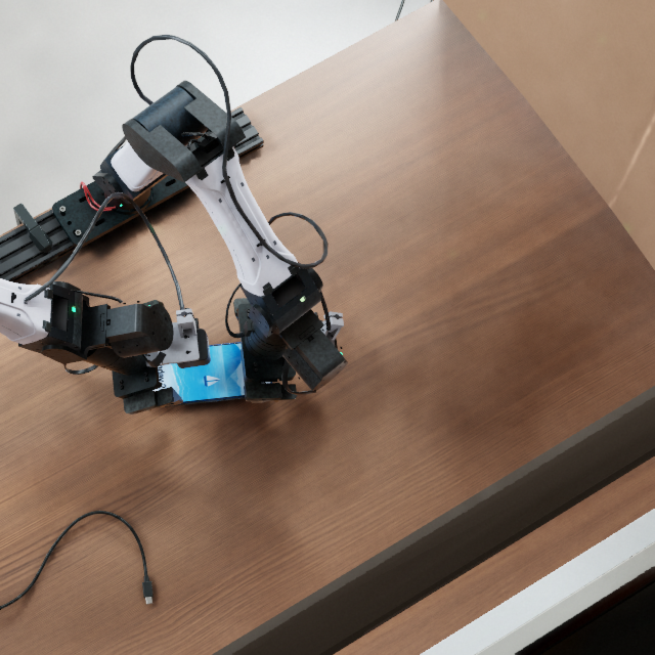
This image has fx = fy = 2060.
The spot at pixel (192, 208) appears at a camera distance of 2.79 m.
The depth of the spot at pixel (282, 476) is 2.67 m.
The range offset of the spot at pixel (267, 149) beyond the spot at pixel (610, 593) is 0.56 m.
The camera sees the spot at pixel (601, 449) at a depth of 1.38 m.
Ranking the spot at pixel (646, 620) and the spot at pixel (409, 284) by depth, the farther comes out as the spot at pixel (409, 284).
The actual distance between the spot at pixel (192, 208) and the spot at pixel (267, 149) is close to 0.13 m.
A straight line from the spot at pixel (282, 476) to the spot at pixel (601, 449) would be 1.33 m long.
